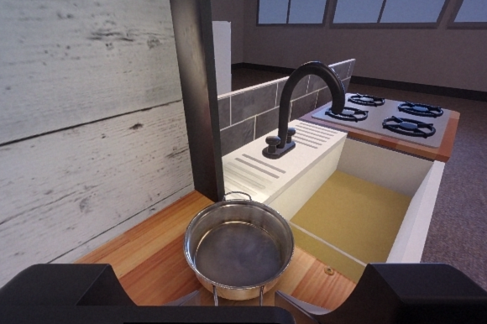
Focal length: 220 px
### Ignore everything else; how wide is the silver metal vessel at (217, 241) (centimetres)? Number only.
9.5

### Looking at this photo, what's the depth of the silver metal vessel at (217, 241) (centimetres)? Number only.
22.2

